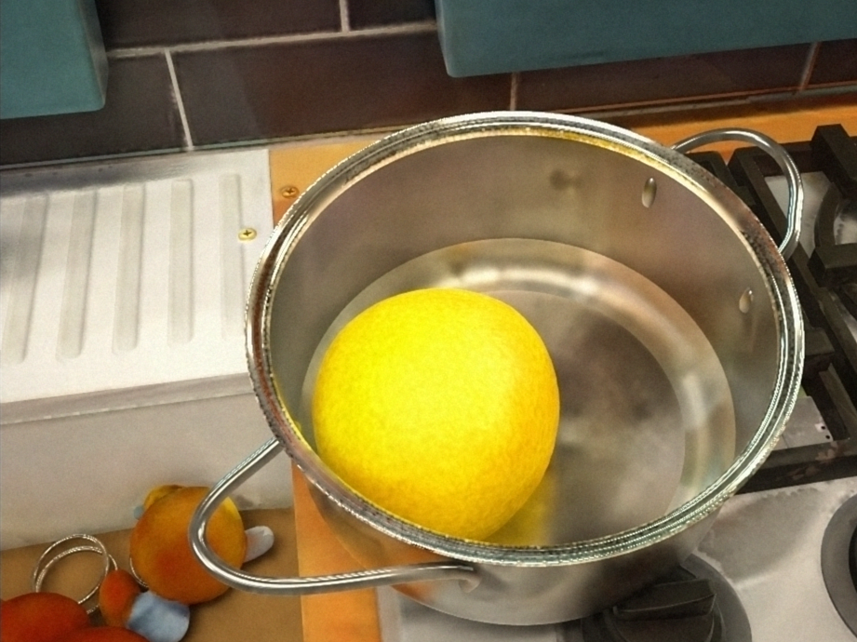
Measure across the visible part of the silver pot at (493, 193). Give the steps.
Actual size ~ 12.3 cm
Opposite edges: (243, 329), (796, 397)
Size in pixels = sqrt((796 - 243)**2 + (397 - 329)**2) = 557 px
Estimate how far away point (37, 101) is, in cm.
33.1
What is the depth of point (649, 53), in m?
0.368
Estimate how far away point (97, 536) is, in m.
0.389
